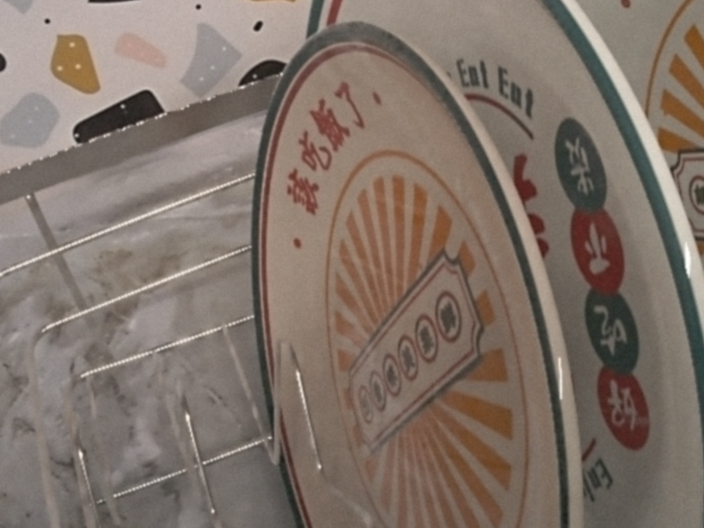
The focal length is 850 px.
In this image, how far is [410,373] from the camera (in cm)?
20.9

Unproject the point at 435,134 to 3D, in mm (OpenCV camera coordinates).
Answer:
(17, -27, 176)

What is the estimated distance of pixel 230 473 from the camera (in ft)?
1.034

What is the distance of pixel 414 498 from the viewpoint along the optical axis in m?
0.217

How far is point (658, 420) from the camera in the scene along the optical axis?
15.2cm

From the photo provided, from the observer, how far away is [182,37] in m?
0.479

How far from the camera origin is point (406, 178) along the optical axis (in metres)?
0.201

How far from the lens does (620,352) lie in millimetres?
161

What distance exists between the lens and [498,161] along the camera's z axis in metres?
0.137

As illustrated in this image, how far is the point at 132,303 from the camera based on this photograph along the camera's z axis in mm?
392

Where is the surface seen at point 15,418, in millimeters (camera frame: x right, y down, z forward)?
(-147, 69, 351)
